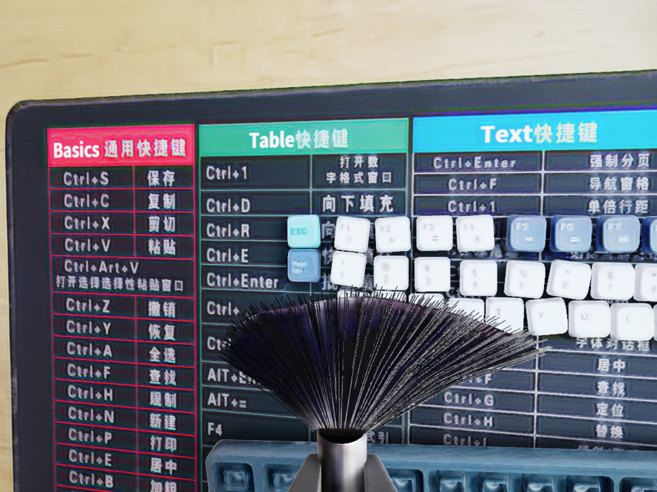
estimated depth of the keycap at (575, 283) = 200mm
jaw tip to the esc keycap at (301, 227) distance = 138mm
sideways move to the keycap at (575, 283) = Right 108mm
